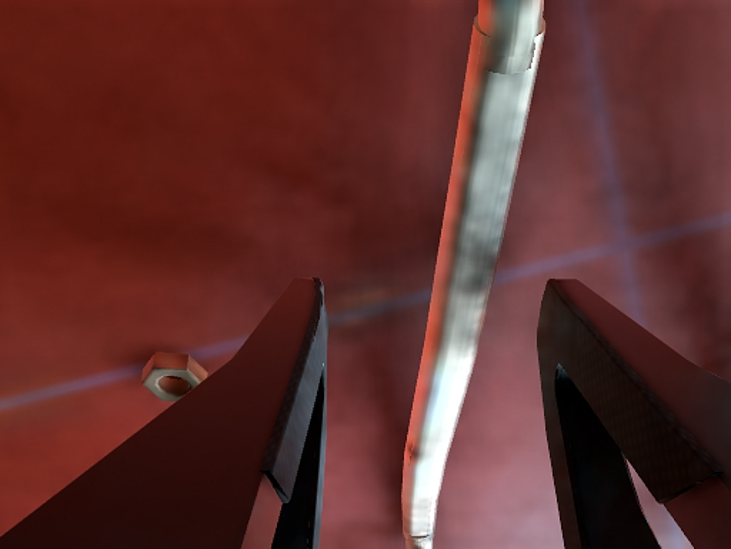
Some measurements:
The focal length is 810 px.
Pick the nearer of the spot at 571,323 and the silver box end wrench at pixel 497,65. silver box end wrench at pixel 497,65
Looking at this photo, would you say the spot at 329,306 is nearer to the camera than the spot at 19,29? nope
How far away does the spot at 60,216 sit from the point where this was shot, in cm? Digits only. 12.7
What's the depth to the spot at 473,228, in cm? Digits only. 10.8
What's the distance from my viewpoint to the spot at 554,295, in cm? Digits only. 12.1
